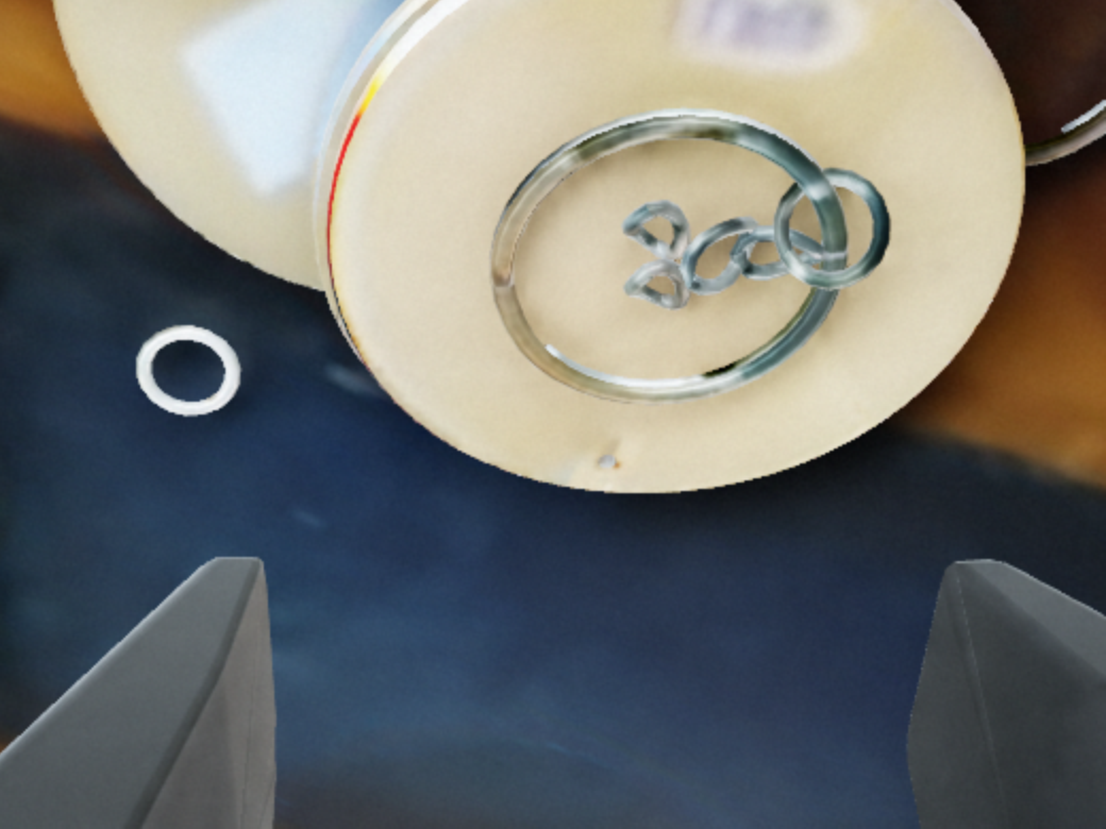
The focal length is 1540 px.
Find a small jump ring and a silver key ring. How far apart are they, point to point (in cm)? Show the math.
Small jump ring: at (230, 364), depth ≈ 12.6 cm
Silver key ring: at (688, 122), depth ≈ 10.4 cm
Offset across the image ≈ 3.7 cm
Depth offset = 12.6 - 10.4 = 2.2 cm
Straight-line distance = sqrt(offset across the image^2 + depth offset^2) = sqrt(3.7^2 + 2.2^2) = 4.3 cm
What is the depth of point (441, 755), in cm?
15.3
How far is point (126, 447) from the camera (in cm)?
13.3
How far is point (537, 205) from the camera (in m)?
0.11
